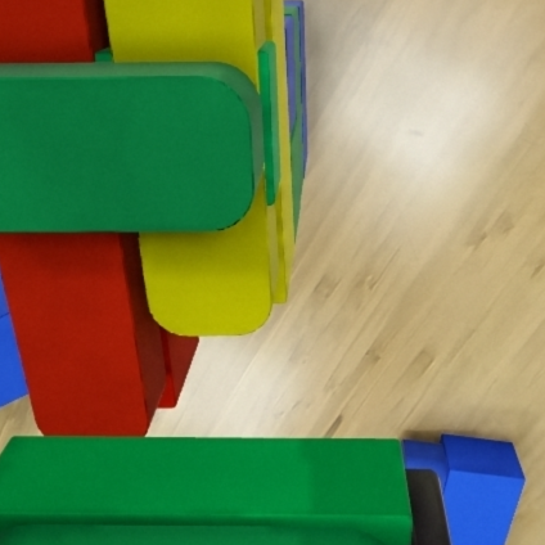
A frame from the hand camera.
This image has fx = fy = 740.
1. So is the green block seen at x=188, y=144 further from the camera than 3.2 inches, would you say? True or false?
true
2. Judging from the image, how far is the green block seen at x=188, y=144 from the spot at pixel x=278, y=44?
2.2 inches
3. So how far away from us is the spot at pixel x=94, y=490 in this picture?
4.2 inches
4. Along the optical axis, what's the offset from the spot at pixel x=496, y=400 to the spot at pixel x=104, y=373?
-7.5 inches
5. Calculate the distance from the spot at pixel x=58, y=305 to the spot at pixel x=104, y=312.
0.4 inches
